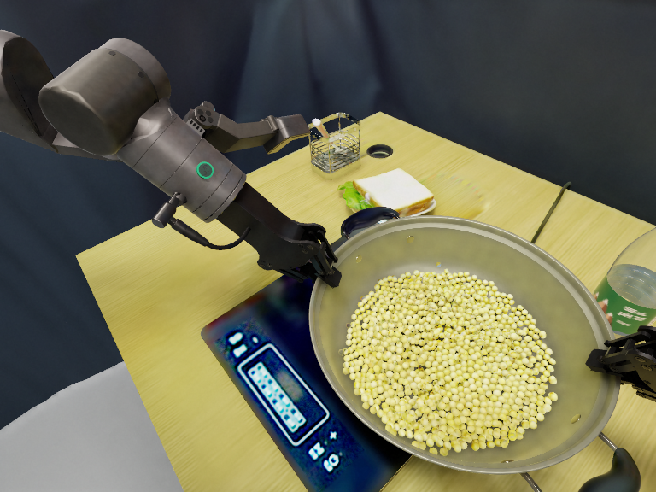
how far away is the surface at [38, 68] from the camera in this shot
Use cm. 28.0 centimetres
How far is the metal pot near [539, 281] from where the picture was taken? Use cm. 40.6 centimetres
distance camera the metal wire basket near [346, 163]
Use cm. 81.9 centimetres
